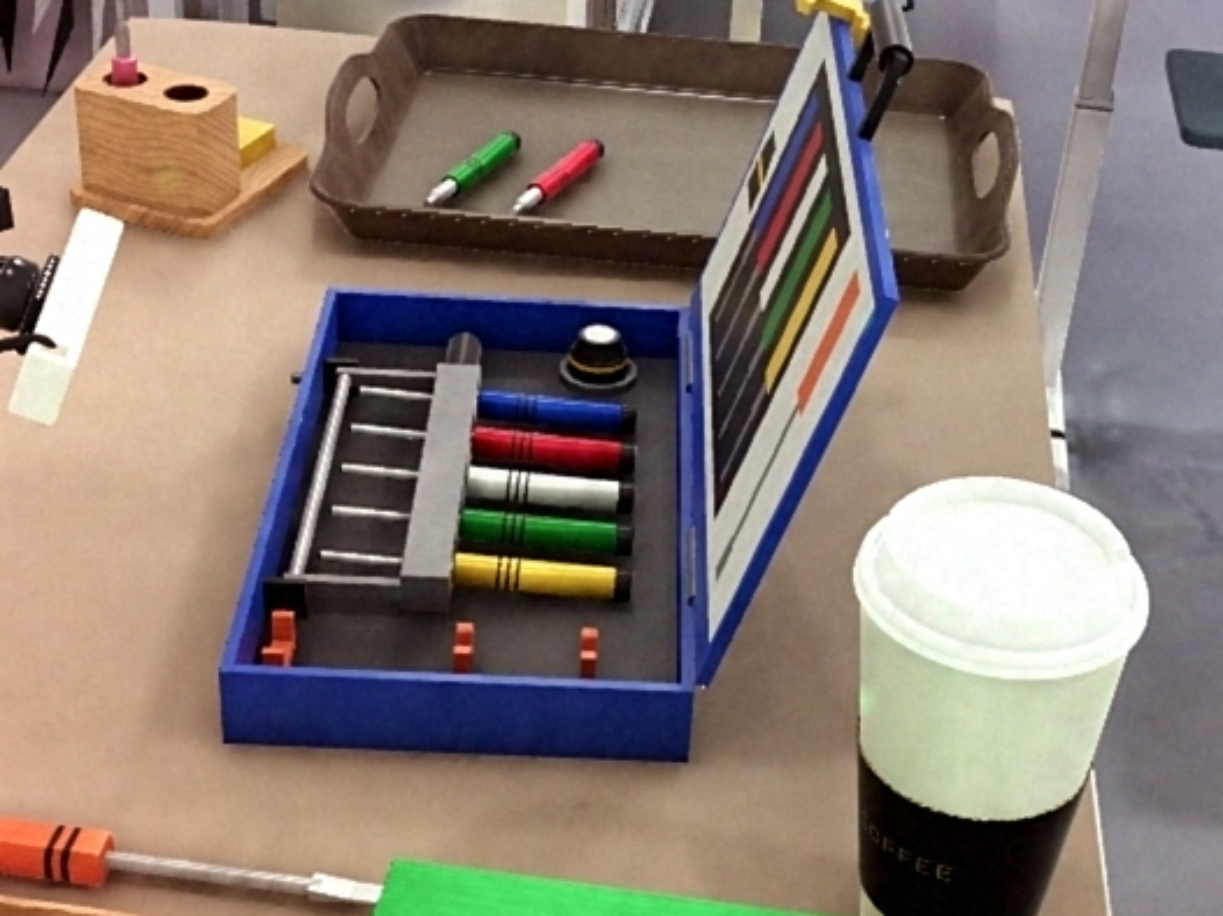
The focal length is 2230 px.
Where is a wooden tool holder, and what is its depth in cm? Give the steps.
Pixel: (187, 182)
Edges: (76, 127), (290, 181)
Apparent size = √((290 - 76)² + (181 - 127)²) = 221 px
Physical size ≈ 12.3 cm
Distance = focal length · physical size / apparent size = 2230 · 12.3 / 221 = 124.1 cm
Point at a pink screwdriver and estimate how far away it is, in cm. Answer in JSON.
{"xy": [126, 68], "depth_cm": 120.8}
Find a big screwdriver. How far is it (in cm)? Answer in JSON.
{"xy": [49, 854], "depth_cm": 78.5}
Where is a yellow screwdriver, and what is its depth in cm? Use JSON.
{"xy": [524, 570], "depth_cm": 93.7}
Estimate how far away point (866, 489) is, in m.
1.055
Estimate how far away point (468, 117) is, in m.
1.375
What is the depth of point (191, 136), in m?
1.193
